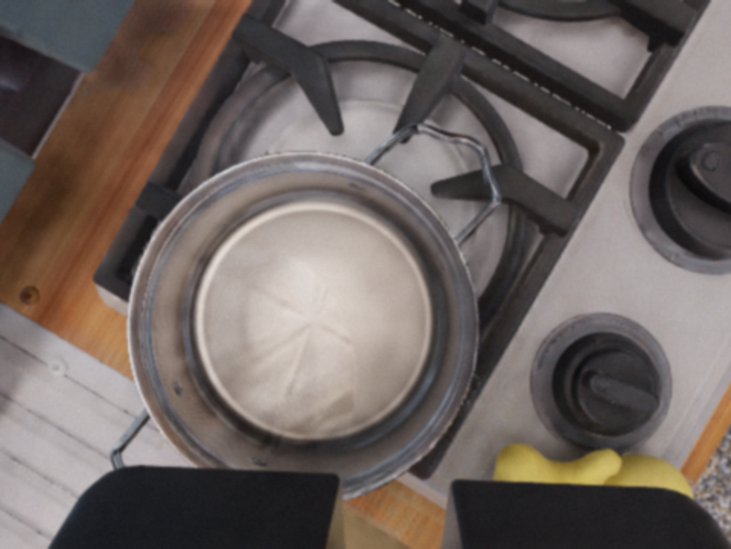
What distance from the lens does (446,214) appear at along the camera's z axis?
22.2cm

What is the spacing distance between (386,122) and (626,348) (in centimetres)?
11.2

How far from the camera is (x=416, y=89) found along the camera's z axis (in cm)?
21.0

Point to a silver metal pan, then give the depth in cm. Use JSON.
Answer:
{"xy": [352, 310], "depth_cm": 20.8}

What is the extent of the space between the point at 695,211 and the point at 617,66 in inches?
2.30

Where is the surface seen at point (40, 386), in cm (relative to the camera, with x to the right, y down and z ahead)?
(-12.2, 4.2, 24.4)

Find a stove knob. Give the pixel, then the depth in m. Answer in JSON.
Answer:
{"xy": [718, 192], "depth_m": 0.203}

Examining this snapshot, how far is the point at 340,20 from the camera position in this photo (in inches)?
9.11

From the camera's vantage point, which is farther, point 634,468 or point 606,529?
point 634,468

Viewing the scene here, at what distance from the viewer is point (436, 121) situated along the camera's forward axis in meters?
0.229

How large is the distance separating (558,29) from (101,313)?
0.197 m

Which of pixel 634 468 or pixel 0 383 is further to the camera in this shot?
pixel 0 383

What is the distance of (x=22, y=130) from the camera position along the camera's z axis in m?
0.231

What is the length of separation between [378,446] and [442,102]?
0.395 feet

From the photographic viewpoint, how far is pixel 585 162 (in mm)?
227

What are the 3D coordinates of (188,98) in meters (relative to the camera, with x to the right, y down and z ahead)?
(-0.067, -0.067, 0.245)

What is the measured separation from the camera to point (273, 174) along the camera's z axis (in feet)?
0.608

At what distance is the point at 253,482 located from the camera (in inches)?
1.95
